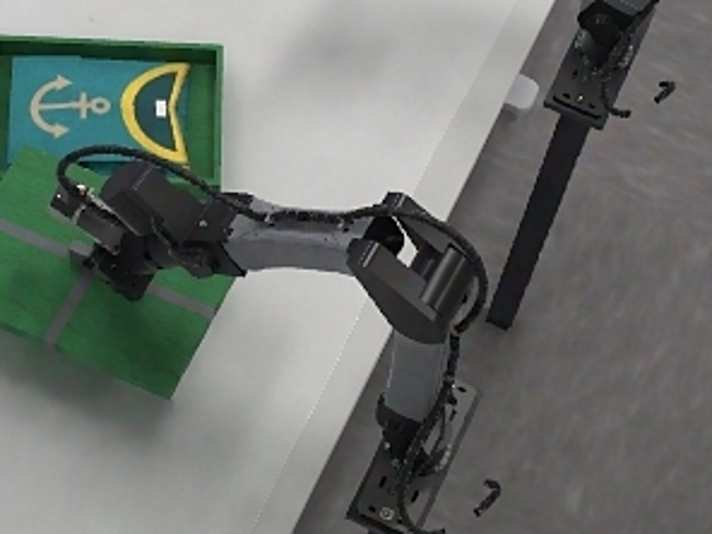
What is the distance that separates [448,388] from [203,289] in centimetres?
33.7

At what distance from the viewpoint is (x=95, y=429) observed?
2.19m

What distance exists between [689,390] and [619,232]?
31.0 centimetres

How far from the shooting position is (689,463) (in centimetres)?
308.9

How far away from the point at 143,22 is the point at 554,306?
103.3cm

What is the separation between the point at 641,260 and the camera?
325.4 centimetres

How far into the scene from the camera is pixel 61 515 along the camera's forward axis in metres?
2.14

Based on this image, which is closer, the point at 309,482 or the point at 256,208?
the point at 256,208

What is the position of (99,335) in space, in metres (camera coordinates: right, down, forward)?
(-0.286, 0.076, 2.146)

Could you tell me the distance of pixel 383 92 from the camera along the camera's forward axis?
2441mm

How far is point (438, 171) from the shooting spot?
2402 mm

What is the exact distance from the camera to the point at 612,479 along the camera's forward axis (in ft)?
10.04

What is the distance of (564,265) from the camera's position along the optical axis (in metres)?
3.23

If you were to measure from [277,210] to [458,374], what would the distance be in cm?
124.2

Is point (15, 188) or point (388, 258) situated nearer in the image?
point (388, 258)

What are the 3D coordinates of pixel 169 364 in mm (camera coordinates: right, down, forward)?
(-207, 108, 2134)

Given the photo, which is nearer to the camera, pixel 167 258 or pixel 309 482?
pixel 167 258

